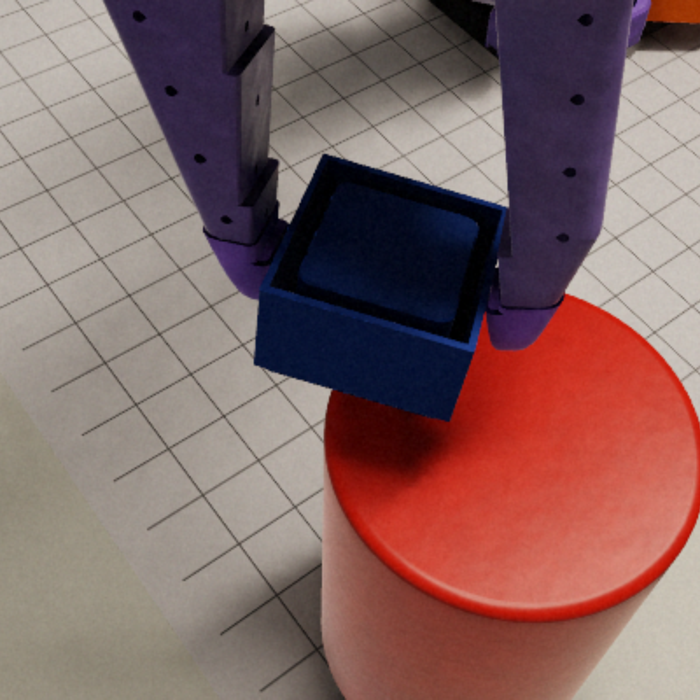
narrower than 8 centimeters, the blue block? yes
